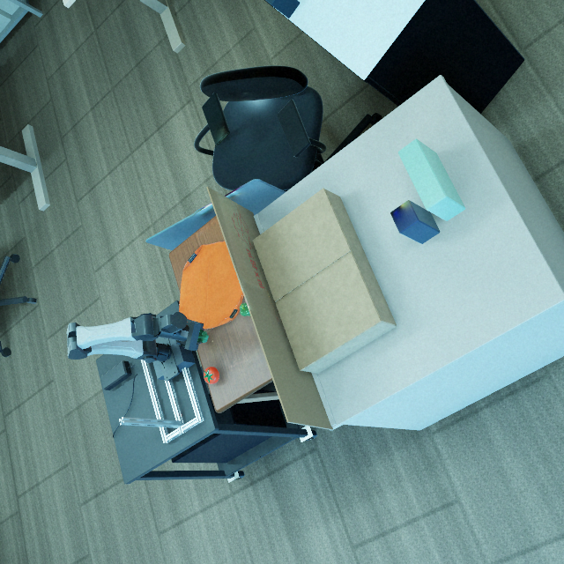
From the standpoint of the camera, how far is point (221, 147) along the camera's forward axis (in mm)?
3090

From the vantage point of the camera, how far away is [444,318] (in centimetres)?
225.0

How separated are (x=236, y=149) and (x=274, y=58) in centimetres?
94.4

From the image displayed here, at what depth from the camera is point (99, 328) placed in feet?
7.96

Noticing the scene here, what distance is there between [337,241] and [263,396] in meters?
0.62

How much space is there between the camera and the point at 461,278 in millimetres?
2242

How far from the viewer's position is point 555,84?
286.3 centimetres

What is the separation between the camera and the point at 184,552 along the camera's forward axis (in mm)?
3521

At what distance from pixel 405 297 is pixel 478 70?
39.73 inches

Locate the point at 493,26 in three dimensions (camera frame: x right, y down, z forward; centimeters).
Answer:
(74.9, -90.1, 269.0)

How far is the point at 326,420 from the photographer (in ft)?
7.86

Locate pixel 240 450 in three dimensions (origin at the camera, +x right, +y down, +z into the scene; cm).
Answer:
(-17.5, 70.5, 318.3)

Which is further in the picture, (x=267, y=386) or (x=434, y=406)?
(x=267, y=386)

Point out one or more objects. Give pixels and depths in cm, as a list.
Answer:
- shipping box [331, 258]: 240.9 cm

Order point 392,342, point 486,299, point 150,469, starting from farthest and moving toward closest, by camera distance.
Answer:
point 150,469 > point 392,342 > point 486,299

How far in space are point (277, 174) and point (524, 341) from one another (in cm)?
111.7

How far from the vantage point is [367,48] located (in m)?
2.52

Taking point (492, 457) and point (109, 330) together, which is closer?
point (109, 330)
